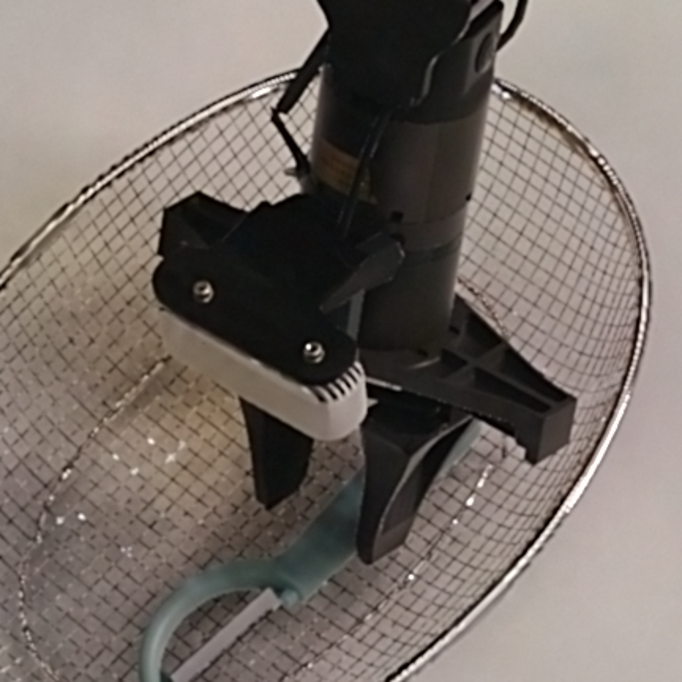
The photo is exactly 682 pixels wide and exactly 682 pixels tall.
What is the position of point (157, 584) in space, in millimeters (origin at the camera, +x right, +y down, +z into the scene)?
(-65, 86, 1867)

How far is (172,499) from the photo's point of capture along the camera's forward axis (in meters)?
1.88

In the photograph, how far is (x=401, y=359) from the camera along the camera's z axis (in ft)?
5.79

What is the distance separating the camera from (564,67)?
1.96 m

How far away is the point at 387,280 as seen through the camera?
173.9cm

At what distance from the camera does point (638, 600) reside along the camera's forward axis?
1857mm

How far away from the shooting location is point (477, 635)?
6.079 ft

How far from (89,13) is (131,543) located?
221mm

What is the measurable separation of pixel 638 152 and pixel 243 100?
0.516 feet

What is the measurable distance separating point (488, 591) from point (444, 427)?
59mm

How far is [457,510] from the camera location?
1.88 meters

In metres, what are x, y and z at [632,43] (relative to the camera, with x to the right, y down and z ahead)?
(0.108, -0.110, 1.961)

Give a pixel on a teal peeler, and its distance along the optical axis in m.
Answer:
(329, 534), 1.838 m

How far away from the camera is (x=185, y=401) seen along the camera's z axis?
6.233 ft
